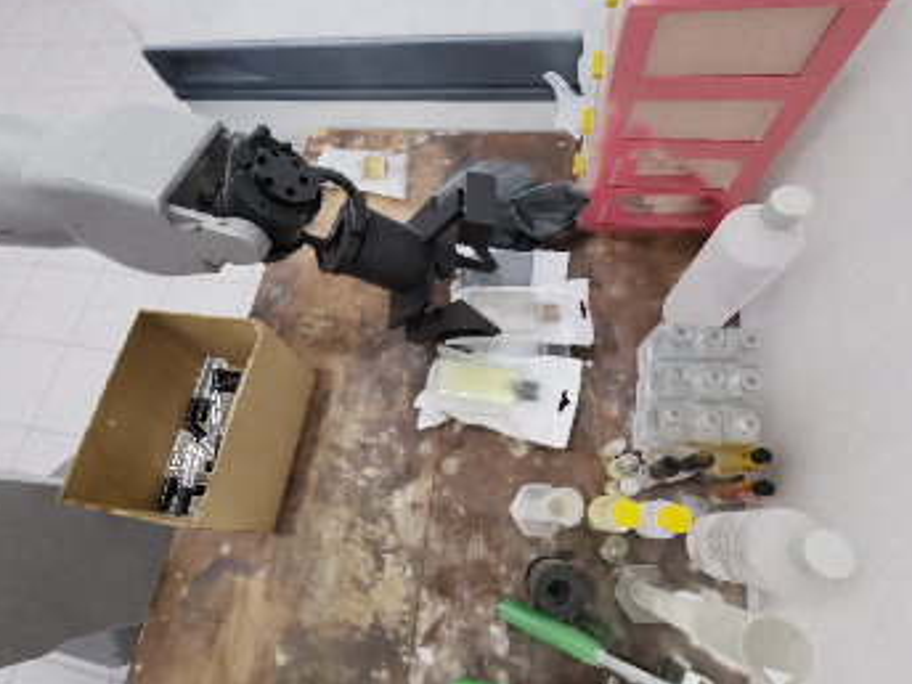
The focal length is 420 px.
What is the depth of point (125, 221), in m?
0.29
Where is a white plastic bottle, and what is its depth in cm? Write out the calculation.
Pixel: (701, 292)
Edge pixels: (705, 244), (755, 294)
Span in the image = √((755 − 705)² + (294 − 244)²) = 71 px
True span ≈ 5.8 cm
Depth = focal length × true span ÷ span in the image = 420 × 5.8 ÷ 71 = 34.3 cm
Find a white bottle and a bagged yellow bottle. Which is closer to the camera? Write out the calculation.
White bottle: at (791, 552), depth ≈ 25.8 cm
Bagged yellow bottle: at (534, 399), depth ≈ 39.7 cm
Depths: 25.8 < 39.7
Closer: white bottle
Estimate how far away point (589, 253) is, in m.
0.48
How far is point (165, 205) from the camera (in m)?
0.28
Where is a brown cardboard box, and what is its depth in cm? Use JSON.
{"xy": [141, 401], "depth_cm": 40.6}
